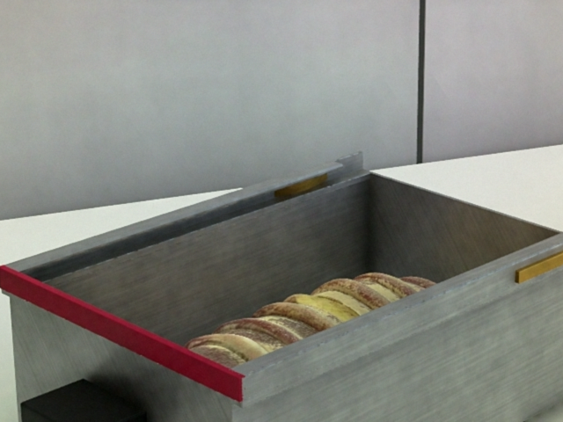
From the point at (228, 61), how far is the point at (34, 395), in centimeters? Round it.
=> 32
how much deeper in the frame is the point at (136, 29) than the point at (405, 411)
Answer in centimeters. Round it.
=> 28
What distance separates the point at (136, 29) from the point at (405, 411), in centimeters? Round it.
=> 34
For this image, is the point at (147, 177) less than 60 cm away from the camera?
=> Nope
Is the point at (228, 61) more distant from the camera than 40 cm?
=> Yep
